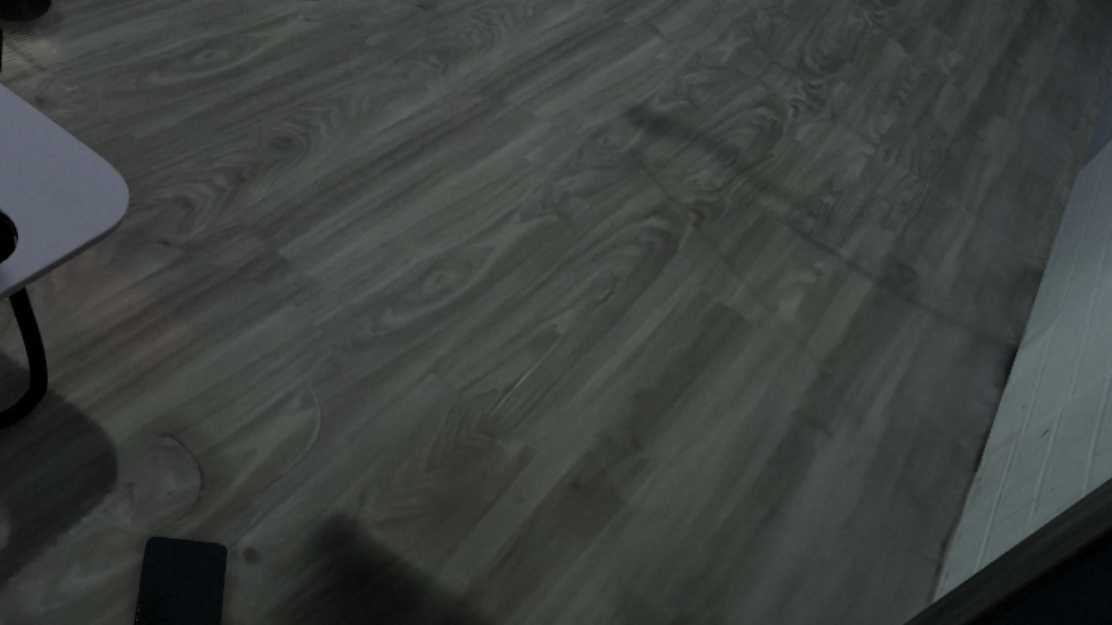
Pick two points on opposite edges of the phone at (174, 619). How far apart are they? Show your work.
Real span: about 7.4 cm
Endpoints: (134, 615), (221, 624)
Span in pixels = sqrt((221 - 134)^2 + (624 - 615)^2) = 87 px
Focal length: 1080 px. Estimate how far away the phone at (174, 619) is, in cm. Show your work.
Distance from the camera = focal length * real span / span in pixels = 1080 * 7.4 / 87 = 91.9 cm
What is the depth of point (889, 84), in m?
2.208
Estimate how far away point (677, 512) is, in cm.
125.7
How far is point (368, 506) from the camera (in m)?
1.108
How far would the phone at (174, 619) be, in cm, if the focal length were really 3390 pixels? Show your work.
Distance from the camera = focal length * real span / span in pixels = 3390 * 7.4 / 87 = 288.3 cm
